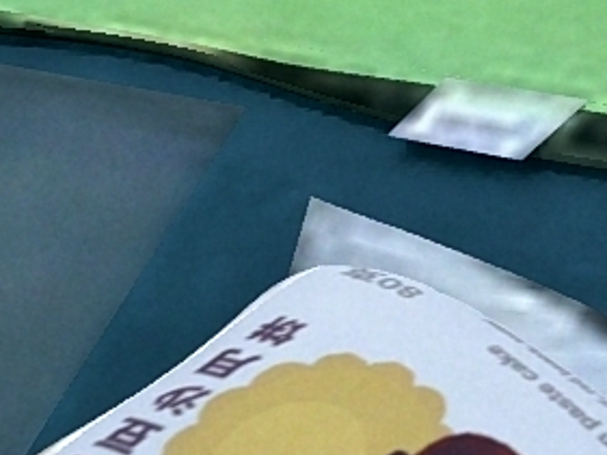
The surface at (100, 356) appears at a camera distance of 27.3 inches.
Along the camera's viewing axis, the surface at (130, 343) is 27.4 inches out.
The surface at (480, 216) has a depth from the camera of 27.8 inches.
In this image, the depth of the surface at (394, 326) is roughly 26.1 inches.
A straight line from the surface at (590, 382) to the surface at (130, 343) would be 2.9 inches long.
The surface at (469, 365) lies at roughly 25.8 inches from the camera.
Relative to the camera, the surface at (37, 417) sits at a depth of 27.0 inches.
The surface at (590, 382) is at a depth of 26.1 inches.
